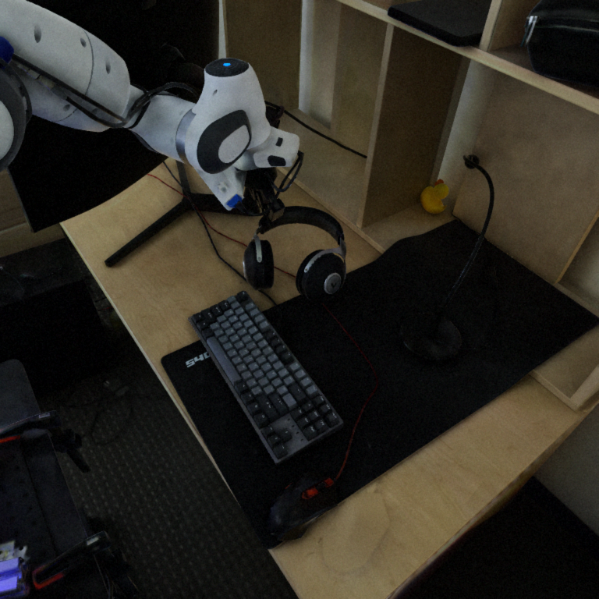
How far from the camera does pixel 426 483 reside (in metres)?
0.781

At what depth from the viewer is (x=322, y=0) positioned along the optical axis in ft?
4.462

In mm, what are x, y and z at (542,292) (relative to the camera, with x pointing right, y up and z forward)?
(527, 16, 1056)

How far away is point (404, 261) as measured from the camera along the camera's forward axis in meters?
1.104

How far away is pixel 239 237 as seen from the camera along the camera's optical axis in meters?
1.182

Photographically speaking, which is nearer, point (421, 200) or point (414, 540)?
point (414, 540)

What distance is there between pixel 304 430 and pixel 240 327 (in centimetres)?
25.0

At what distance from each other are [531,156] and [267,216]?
55.3 cm

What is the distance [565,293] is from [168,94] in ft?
2.952

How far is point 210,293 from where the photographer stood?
3.450ft

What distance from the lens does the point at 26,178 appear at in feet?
2.928

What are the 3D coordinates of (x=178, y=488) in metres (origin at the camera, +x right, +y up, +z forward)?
(-0.379, -0.591, 1.521)

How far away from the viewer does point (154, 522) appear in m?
1.451

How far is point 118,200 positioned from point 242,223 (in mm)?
341

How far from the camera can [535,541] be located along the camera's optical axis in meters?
1.446

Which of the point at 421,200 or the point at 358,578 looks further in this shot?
the point at 421,200

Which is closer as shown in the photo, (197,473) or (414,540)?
(414,540)
